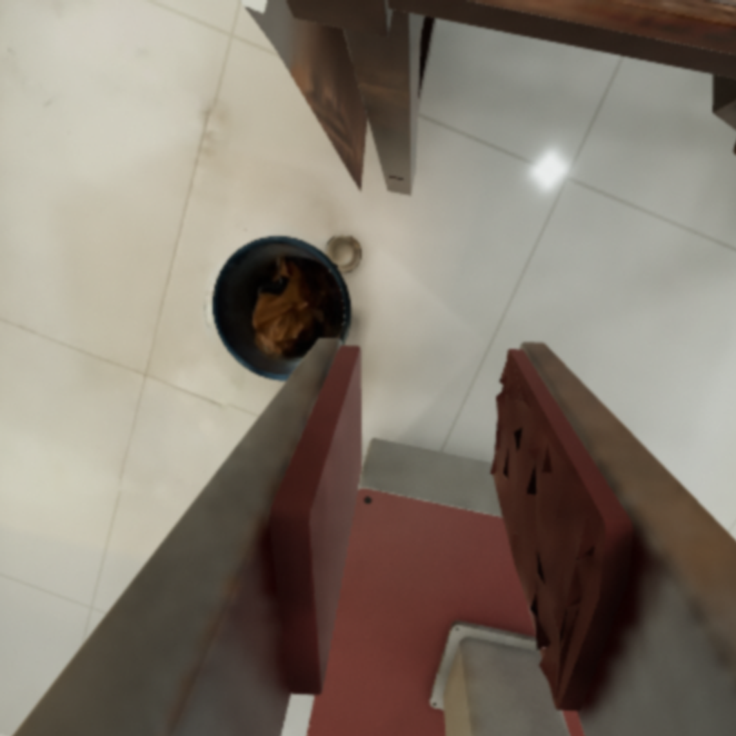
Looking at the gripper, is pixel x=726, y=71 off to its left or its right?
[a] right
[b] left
a
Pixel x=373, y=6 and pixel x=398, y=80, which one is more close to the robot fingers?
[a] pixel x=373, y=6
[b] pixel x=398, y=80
a
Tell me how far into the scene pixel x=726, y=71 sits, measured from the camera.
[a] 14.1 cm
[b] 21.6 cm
b
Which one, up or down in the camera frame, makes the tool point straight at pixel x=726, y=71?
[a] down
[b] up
b
